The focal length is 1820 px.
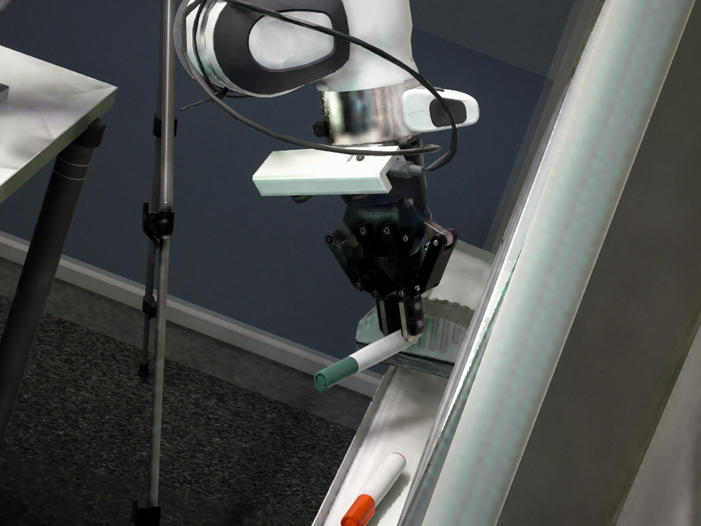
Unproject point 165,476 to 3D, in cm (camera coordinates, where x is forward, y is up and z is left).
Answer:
(275.9, -32.3, 28.0)

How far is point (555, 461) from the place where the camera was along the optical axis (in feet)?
9.24

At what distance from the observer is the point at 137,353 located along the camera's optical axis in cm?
311.6

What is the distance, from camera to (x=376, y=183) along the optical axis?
1440 mm

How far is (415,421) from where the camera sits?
1.62m

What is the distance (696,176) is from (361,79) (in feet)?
4.08

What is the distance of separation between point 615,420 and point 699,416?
1.361 ft

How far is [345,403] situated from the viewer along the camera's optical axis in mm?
3195

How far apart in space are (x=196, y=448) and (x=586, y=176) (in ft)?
7.15

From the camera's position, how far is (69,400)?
2885 millimetres

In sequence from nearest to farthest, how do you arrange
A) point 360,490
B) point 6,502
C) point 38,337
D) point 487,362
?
1. point 487,362
2. point 360,490
3. point 6,502
4. point 38,337

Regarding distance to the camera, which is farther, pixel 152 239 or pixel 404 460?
pixel 152 239

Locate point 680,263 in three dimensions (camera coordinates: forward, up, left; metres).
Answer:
(2.684, -0.001, -0.486)

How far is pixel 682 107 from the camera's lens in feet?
8.57

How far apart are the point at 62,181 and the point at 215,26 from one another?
0.58 m

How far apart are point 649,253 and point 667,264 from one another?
32mm

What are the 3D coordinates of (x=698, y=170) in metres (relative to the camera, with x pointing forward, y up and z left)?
(2.637, 0.133, -0.503)

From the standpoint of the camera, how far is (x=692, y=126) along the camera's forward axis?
2619 millimetres

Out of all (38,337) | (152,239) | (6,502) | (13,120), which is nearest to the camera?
(13,120)

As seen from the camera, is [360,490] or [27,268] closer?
[360,490]

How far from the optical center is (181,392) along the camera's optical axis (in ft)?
9.96

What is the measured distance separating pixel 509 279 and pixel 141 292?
98.23 inches

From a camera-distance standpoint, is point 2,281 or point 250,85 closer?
point 250,85
